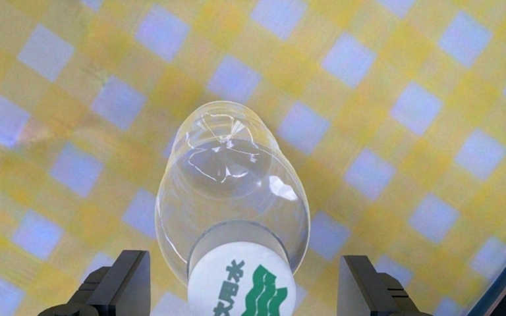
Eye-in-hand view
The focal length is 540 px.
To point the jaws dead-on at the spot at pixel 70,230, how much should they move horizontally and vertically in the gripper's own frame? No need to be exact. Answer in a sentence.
In the tool frame, pointing the fingers straight at the spot at pixel 70,230 calls for a shift of 12 centimeters left and 5 centimeters down.

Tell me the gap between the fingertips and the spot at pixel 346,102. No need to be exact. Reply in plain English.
Distance from the fingertips to the spot at pixel 346,102: 22 centimeters.

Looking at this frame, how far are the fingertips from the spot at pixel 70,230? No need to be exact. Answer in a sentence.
Right now, the spot at pixel 70,230 is 24 centimeters from the gripper tips.

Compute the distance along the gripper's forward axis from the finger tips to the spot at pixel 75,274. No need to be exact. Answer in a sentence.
Along the gripper's pointing direction, the spot at pixel 75,274 lies ahead of the fingertips by 21 centimeters.

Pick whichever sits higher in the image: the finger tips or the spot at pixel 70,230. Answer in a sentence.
In the image, the spot at pixel 70,230 appears higher than the finger tips.

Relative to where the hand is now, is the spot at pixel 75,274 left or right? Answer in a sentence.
The lateral correction needed for the spot at pixel 75,274 is to the left.

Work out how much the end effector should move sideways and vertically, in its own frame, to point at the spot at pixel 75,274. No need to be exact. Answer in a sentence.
Aligning the claw with the spot at pixel 75,274 in gripper coordinates takes 12 centimeters left and 8 centimeters down.

